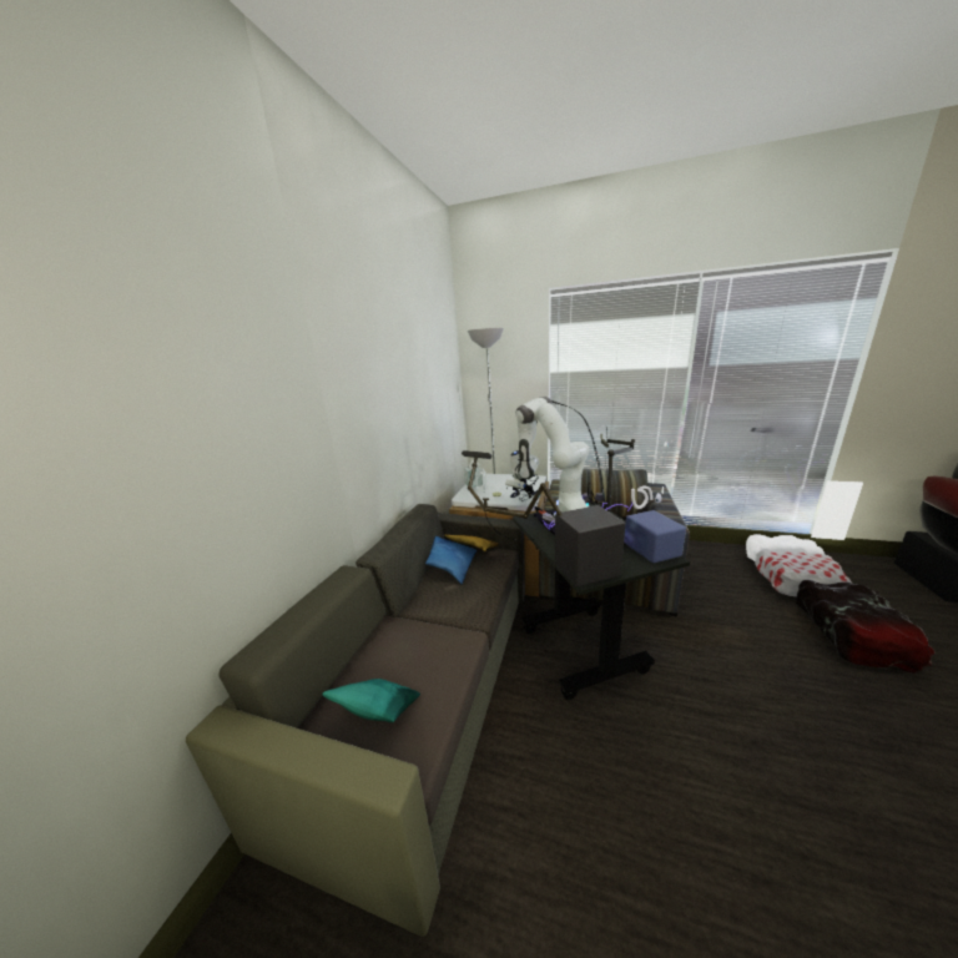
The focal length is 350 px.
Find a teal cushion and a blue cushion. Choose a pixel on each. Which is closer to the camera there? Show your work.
Teal cushion: at (388, 709), depth ≈ 114.8 cm
Blue cushion: at (438, 555), depth ≈ 202.7 cm
Comparison: 114.8 < 202.7
Closer: teal cushion
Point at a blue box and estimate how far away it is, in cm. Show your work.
Position in the image: (660, 539)
Edges: (643, 556), (664, 515)
Span in pixels = sqrt((664 - 643)^2 + (556 - 515)^2) = 46 px
Actual span ≈ 21.3 cm
Depth = focal length * actual span / span in pixels = 350 * 21.3 / 46 = 162.1 cm
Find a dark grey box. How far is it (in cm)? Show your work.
Position in the image: (575, 553)
Edges: (590, 506), (590, 583)
Span in pixels = 583 - 506 = 77 px
Actual span ≈ 31.9 cm
Depth = focal length * actual span / span in pixels = 350 * 31.9 / 77 = 145.0 cm
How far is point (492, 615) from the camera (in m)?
1.717
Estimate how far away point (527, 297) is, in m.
2.811
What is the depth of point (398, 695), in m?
1.232
